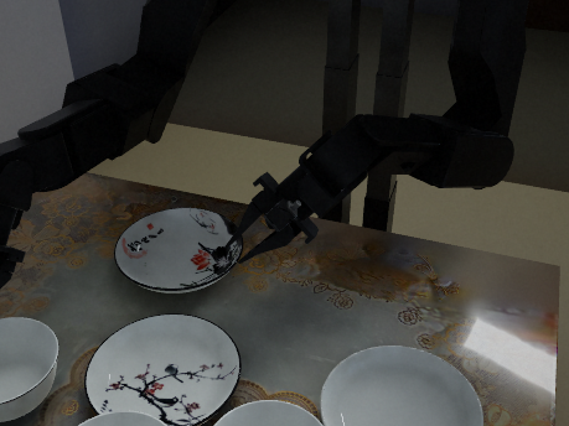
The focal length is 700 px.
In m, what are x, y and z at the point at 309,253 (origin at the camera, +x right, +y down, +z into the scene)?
(0.037, 0.060, 1.045)

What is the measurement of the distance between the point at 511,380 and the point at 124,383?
46.8 cm

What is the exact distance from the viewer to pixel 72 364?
0.88m

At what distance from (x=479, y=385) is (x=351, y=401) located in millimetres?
160

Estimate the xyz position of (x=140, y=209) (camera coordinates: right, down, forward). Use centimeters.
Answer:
(-23.1, -0.5, 113.2)

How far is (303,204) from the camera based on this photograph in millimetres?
864

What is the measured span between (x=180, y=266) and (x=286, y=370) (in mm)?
240

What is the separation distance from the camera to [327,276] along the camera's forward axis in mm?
1003

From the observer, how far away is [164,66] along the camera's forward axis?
43.28 inches

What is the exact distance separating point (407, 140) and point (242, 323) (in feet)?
1.07

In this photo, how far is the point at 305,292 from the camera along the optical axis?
97.7cm

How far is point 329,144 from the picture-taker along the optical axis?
2.780 ft

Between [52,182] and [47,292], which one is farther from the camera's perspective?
[47,292]

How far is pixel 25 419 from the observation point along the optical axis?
31.98 inches

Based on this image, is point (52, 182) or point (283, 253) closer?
point (52, 182)

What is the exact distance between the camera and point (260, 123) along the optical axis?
281.3 cm

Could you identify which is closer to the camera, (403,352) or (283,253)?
(403,352)
